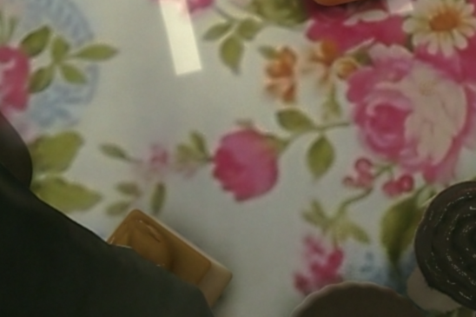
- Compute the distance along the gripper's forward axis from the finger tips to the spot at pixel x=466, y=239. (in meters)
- 0.012 meters.
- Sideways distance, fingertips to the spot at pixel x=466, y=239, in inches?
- 0.9 inches right.
